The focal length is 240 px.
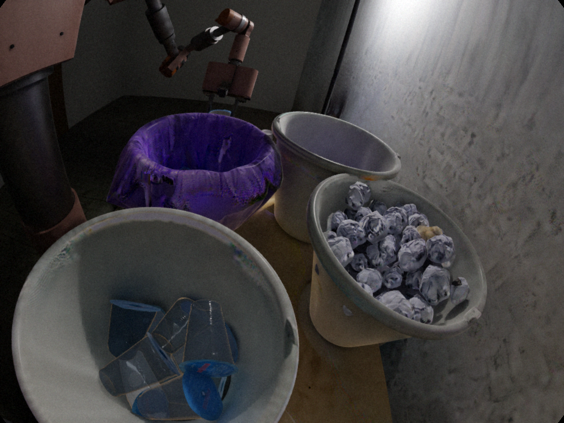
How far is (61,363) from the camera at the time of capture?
0.457 ft

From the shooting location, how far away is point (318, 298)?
0.35 metres

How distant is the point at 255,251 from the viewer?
0.25 m

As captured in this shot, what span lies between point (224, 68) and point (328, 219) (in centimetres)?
50.9

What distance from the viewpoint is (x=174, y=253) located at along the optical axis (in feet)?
0.96

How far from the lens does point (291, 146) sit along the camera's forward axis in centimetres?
42.2

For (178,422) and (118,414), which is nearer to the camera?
(118,414)

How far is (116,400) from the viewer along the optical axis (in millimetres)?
192

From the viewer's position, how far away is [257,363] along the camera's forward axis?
0.23m

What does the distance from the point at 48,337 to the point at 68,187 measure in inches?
15.62

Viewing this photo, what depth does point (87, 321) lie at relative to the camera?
0.22 m

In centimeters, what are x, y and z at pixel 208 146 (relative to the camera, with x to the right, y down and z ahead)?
(-18.1, -16.1, 55.8)

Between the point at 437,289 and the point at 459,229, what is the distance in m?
0.18

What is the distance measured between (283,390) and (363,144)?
0.61 meters

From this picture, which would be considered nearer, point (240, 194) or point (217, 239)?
point (217, 239)

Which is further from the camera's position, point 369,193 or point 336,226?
point 369,193

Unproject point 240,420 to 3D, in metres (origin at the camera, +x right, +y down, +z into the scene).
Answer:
(-0.036, 0.185, 0.153)
